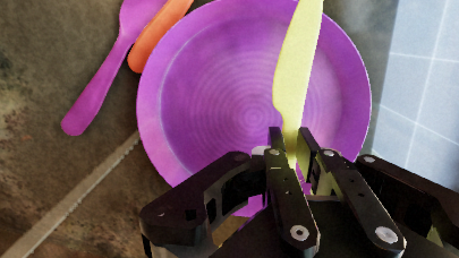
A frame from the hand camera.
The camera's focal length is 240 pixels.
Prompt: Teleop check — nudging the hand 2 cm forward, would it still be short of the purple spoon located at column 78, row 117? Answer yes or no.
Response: Yes.

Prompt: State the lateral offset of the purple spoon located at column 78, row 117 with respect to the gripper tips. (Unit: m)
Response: It's 0.172 m left.

